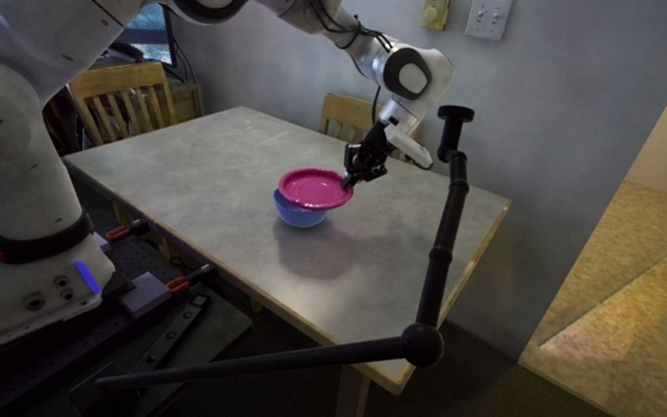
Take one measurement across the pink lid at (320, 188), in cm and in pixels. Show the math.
Physical size ≈ 17.5 cm
Edge pixels: (278, 188), (353, 188)
Apparent size = 353 - 278 = 75 px
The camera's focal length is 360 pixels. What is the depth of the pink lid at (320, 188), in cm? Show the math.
Depth = focal length × physical size / apparent size = 360 × 17.5 / 75 = 84.0 cm
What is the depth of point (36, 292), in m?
0.562
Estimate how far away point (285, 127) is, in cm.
146.5
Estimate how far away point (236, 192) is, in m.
1.026
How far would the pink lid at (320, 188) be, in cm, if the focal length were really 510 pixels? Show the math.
Depth = focal length × physical size / apparent size = 510 × 17.5 / 75 = 119.0 cm
